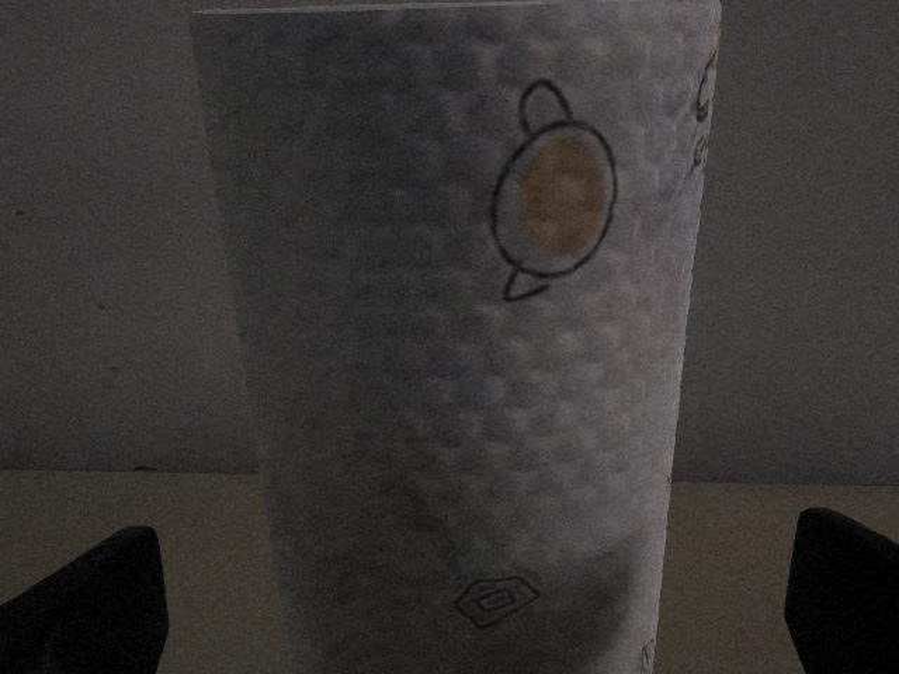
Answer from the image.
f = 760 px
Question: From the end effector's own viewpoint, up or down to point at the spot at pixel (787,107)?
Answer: Up

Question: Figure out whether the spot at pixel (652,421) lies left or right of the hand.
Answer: Right

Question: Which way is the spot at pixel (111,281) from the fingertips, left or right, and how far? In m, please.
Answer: Left by 0.182 m

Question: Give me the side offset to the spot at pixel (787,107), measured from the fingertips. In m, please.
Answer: Right by 0.141 m

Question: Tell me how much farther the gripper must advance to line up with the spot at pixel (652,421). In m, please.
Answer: Around 0.006 m

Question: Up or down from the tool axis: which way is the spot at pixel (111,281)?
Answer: Down

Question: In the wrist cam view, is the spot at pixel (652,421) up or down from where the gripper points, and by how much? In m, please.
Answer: Up by 0.024 m

